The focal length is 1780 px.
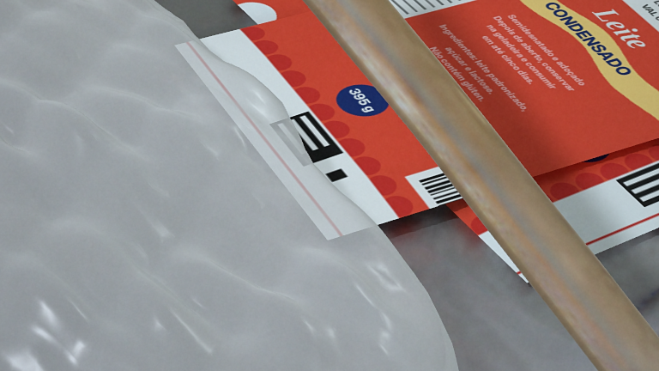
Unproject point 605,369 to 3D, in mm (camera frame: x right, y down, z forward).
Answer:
(52, 35, 336)

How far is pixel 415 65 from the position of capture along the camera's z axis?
1.125 feet

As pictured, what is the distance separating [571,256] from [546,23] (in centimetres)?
25.0

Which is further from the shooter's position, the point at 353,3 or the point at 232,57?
the point at 232,57

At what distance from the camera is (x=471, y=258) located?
49.7cm

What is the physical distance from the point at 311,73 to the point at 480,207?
8.40 inches

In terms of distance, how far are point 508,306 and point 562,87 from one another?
0.095 m

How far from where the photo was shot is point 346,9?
346mm

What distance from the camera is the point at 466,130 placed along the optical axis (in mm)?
341

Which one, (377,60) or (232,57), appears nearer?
(377,60)

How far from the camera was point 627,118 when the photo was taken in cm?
53.9

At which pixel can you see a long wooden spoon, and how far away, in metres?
(404, 80), 0.343 metres

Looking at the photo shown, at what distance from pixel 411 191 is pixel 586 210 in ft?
0.167

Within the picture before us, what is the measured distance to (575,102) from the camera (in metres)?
0.543

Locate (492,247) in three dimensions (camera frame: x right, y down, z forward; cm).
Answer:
(4.6, 1.7, 49.7)

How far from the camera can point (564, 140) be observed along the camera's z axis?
52.9 centimetres

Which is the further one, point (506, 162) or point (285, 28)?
point (285, 28)

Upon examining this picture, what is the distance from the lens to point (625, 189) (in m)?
0.519
